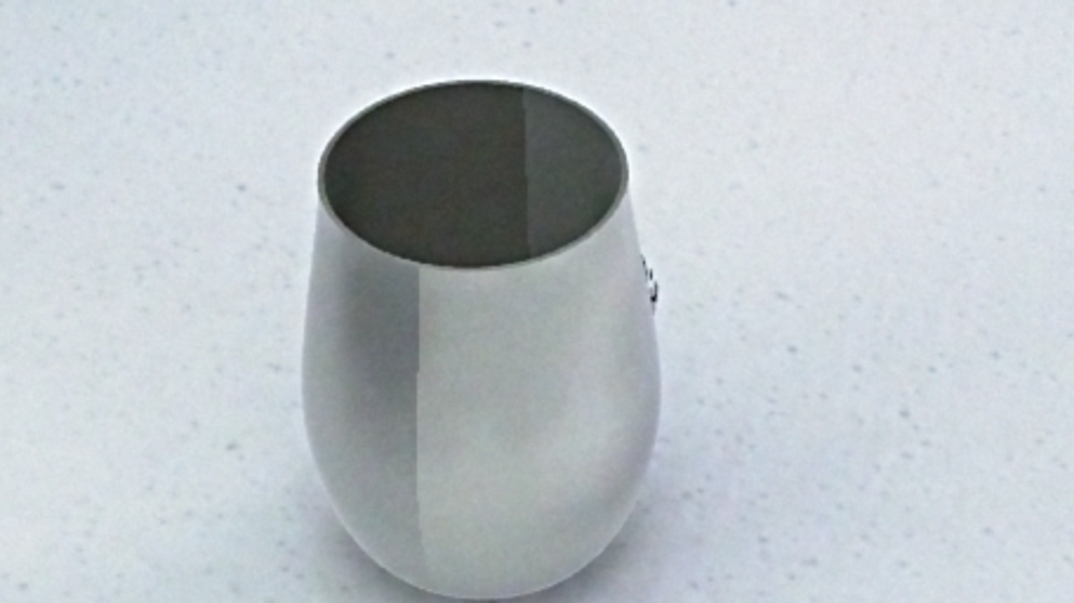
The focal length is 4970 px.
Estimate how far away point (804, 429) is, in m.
1.27
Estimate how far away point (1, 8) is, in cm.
139.8
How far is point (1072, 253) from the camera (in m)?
1.32
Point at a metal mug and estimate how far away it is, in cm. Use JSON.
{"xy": [491, 444], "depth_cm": 116.5}
